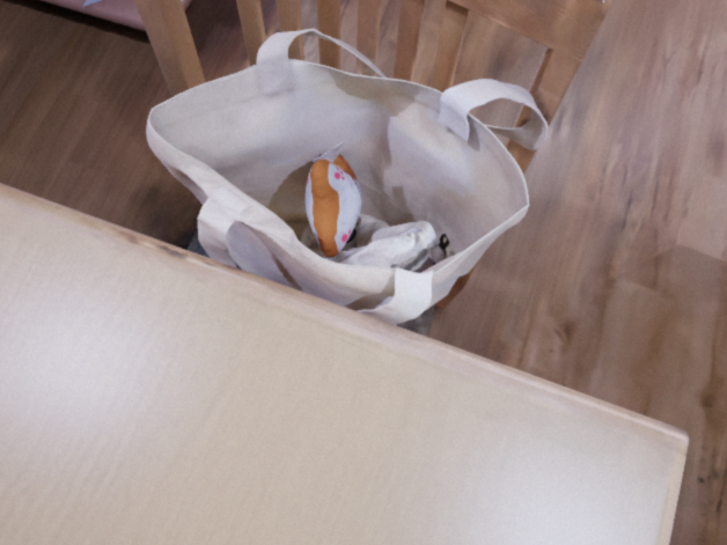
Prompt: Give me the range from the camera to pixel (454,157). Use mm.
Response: 482 millimeters

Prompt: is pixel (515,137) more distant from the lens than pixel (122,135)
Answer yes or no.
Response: no

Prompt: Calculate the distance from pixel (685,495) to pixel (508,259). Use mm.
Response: 647 millimeters

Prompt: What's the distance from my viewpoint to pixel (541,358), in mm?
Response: 1155 millimeters

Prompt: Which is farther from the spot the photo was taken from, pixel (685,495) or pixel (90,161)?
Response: pixel (90,161)

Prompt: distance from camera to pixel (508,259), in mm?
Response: 1232 millimeters

